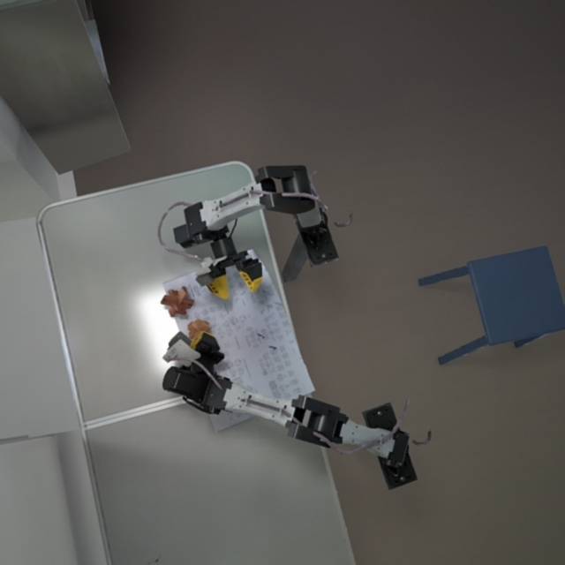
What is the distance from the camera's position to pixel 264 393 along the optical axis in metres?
1.743

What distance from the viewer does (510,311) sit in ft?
6.969

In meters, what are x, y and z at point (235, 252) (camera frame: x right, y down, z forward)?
(-0.114, -0.072, 1.596)

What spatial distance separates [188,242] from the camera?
1614 millimetres

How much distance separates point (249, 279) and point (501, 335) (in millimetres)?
967

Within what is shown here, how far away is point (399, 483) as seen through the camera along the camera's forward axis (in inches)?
67.35

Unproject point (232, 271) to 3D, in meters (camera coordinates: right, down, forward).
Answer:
(-0.136, -0.030, 1.794)

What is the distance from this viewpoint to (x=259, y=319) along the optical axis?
177.7 cm

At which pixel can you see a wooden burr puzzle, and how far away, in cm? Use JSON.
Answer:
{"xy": [179, 298], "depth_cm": 171.9}

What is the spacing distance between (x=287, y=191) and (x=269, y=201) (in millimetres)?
68

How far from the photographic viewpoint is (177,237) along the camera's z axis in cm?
160.0

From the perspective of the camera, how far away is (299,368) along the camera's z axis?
1.757 metres

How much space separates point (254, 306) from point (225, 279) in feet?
0.509

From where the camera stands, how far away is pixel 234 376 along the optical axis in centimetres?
174.4

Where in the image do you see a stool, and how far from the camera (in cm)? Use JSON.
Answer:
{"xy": [508, 297], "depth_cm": 213.2}

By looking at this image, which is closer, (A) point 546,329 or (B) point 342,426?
(B) point 342,426

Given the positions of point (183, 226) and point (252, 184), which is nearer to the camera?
point (252, 184)

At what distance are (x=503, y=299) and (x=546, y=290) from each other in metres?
0.151

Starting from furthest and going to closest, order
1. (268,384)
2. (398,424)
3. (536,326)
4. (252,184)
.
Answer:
(536,326)
(268,384)
(398,424)
(252,184)
